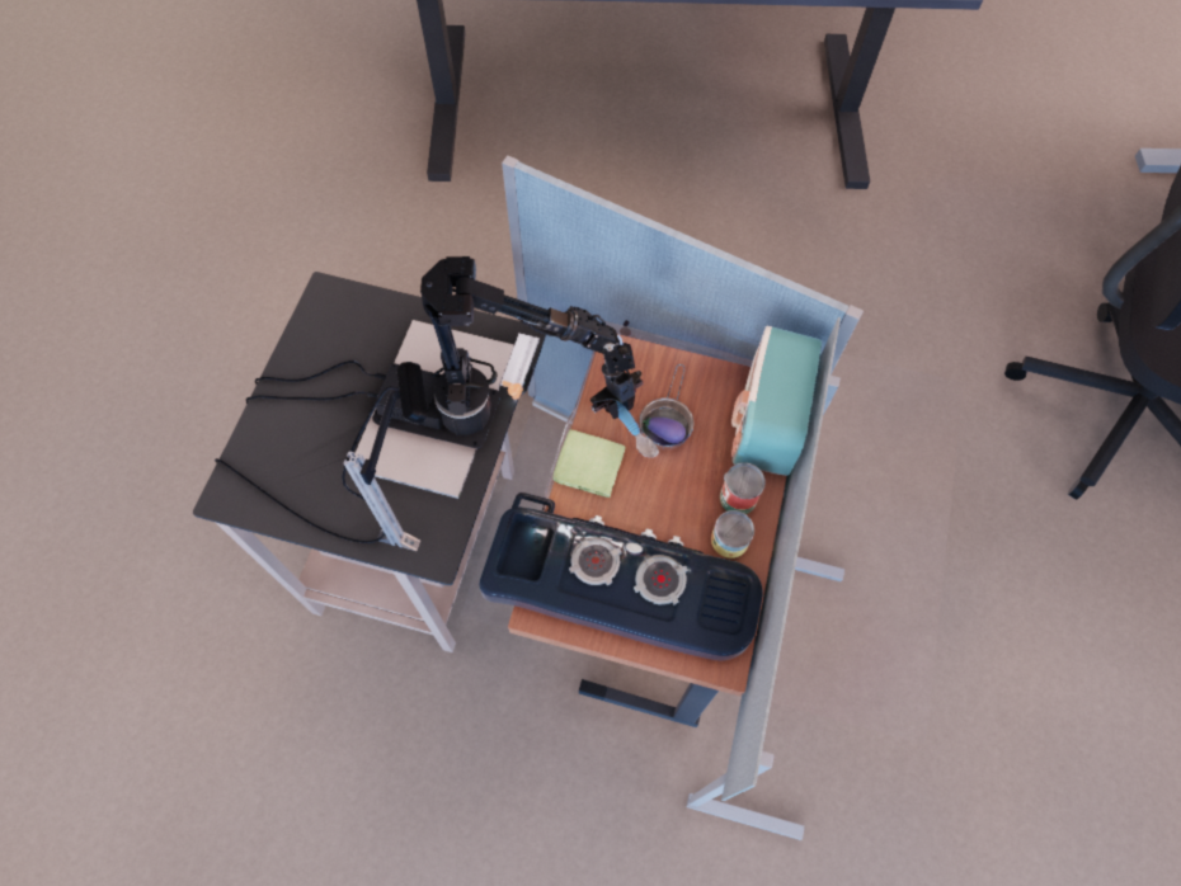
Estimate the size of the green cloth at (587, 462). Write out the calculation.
Real size ~ 10.6 cm
Opposite edges: (560, 454), (616, 472)
Size in the image = sqrt((616 - 560)**2 + (472 - 454)**2) = 59 px
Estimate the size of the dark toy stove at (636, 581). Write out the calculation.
Real size ~ 44.9 cm
Opposite edges: (492, 542), (759, 614)
Size in the image = sqrt((759 - 492)**2 + (614 - 542)**2) = 277 px
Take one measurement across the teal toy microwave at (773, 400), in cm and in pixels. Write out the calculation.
Real size ~ 12.3 cm
Opposite edges: (740, 392), (811, 409)
Size in the image = sqrt((811 - 740)**2 + (409 - 392)**2) = 73 px
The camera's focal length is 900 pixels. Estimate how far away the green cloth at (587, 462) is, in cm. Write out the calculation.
Depth = focal length * real size / size in the image = 900 * 10.6 / 59 = 161.7 cm
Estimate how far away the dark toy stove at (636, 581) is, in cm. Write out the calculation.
Depth = focal length * real size / size in the image = 900 * 44.9 / 277 = 145.9 cm
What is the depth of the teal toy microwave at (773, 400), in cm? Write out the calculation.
Depth = focal length * real size / size in the image = 900 * 12.3 / 73 = 151.6 cm
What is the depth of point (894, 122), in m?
2.957
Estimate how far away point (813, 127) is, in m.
2.937
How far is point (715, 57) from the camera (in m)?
3.064
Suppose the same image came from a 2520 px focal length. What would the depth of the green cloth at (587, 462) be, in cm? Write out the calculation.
Depth = focal length * real size / size in the image = 2520 * 10.6 / 59 = 452.7 cm
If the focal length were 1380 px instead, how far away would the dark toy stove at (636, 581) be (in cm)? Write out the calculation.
Depth = focal length * real size / size in the image = 1380 * 44.9 / 277 = 223.7 cm
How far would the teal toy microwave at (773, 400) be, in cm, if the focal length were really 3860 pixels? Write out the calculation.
Depth = focal length * real size / size in the image = 3860 * 12.3 / 73 = 650.4 cm
